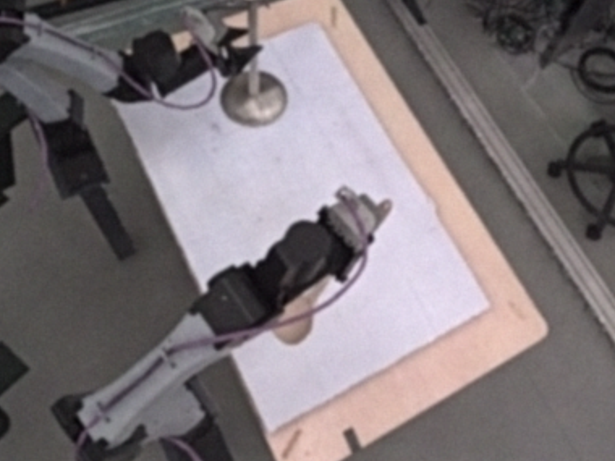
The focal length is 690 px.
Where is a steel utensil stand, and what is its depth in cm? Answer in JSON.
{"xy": [248, 105], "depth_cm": 151.5}
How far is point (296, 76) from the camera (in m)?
1.590
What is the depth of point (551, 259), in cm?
219.2
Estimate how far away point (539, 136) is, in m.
2.394
